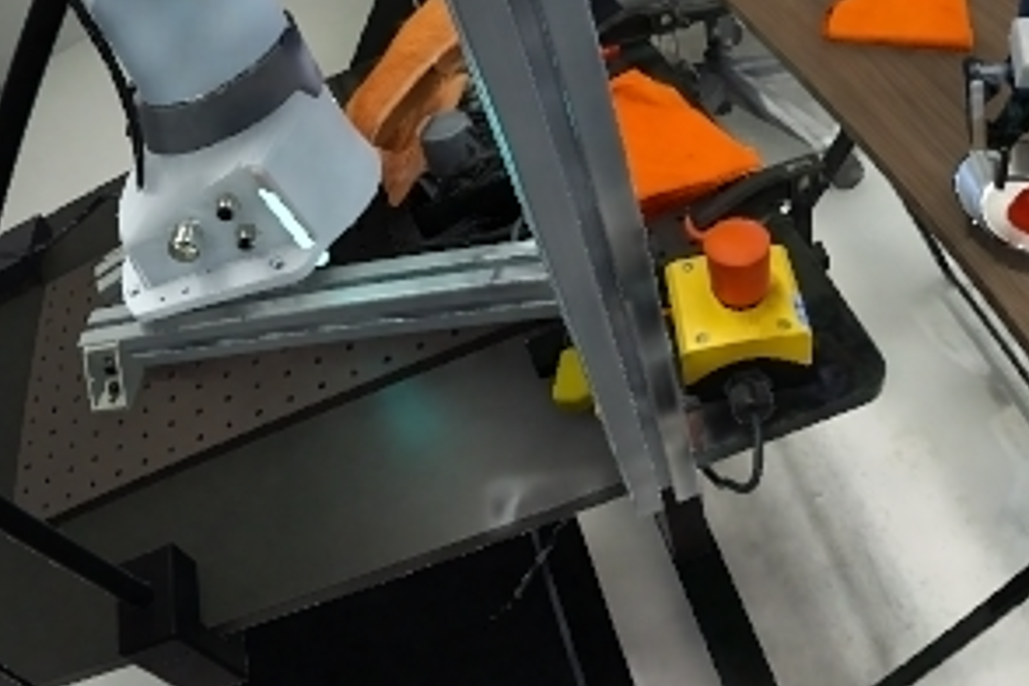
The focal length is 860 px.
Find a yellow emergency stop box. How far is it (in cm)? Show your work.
Pixel: (757, 323)
Opposite edges: (723, 221), (758, 415)
Span in the image = sqrt((758 - 723)^2 + (415 - 221)^2) = 197 px
True span ≈ 11.3 cm
Depth = focal length * true span / span in the image = 860 * 11.3 / 197 = 49.3 cm
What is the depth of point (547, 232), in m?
0.303
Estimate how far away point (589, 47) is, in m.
0.248
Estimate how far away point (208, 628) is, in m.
0.513
